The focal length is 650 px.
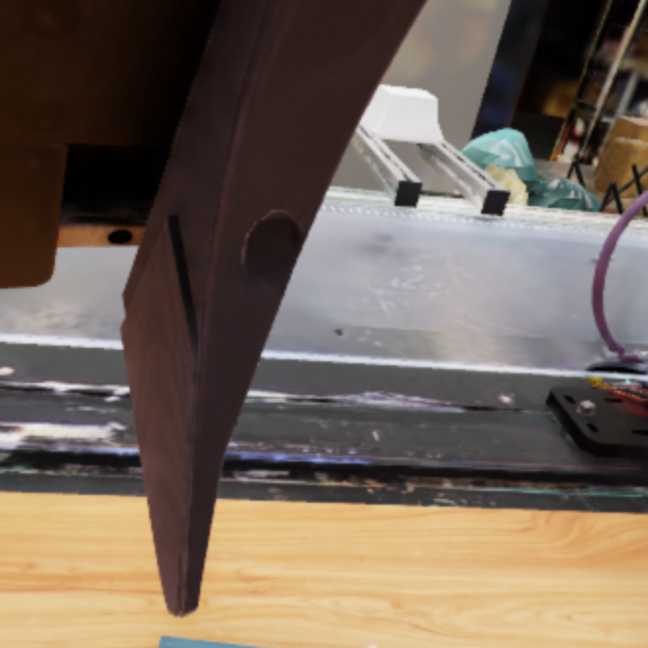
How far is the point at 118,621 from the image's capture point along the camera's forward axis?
0.255 meters

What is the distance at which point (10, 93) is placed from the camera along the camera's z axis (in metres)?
0.100

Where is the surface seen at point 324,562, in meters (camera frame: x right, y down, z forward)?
(0.000, 0.122, 0.312)

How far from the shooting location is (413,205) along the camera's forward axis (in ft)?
3.020

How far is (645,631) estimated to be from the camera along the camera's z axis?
0.311 metres

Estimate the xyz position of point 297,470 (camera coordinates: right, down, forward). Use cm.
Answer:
(-1.7, 9.2, 38.9)

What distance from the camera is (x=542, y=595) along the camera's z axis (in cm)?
32.0

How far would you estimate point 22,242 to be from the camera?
0.441ft

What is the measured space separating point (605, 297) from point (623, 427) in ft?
0.947

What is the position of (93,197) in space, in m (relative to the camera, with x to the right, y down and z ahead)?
(-0.051, -0.026, 0.149)

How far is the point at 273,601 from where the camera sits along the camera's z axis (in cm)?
28.2

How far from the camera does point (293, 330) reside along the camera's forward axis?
0.538 meters

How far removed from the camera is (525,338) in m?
0.599
